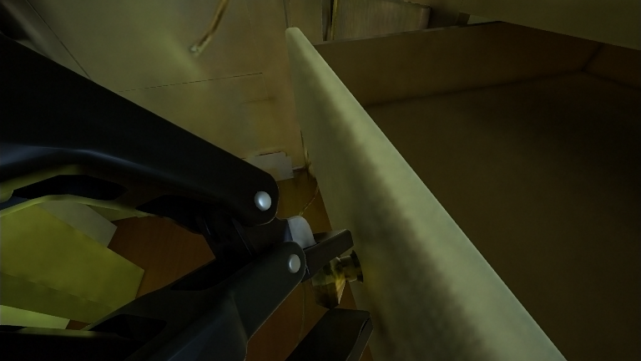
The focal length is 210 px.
the surface at (227, 17) depth value (millimetres): 669
the surface at (578, 272) depth value (millimetres): 130
the surface at (637, 73) depth (from camera) (millimetres): 285
depth difference (the surface at (291, 179) farther than the surface at (55, 257)) (millimetres): 645
distance from camera to the surface at (588, 73) (millimetres): 329
distance from camera to the surface at (508, 17) (millimetres): 200
